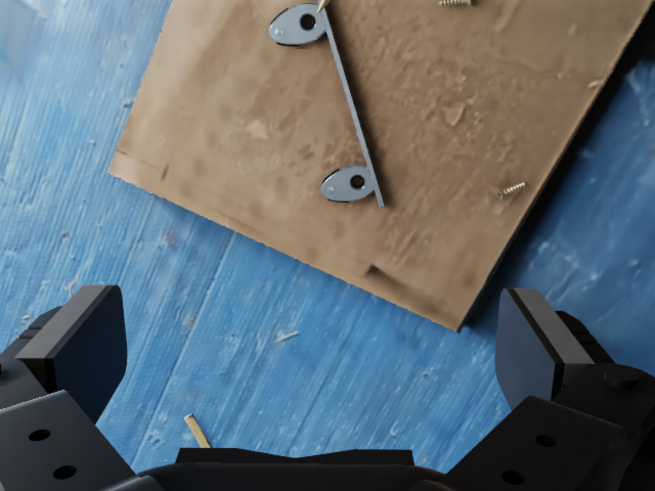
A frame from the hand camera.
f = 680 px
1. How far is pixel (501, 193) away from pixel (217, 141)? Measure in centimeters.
Approximately 17.4 cm.
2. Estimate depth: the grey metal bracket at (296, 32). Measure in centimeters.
The depth is 38.4 cm.
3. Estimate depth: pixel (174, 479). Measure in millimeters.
It's about 83 mm away.
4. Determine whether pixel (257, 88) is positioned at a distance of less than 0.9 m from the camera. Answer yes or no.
Yes.
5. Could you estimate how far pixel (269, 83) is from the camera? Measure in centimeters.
I'd estimate 39.8 cm.
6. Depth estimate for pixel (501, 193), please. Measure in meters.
It's roughly 0.407 m from the lens.
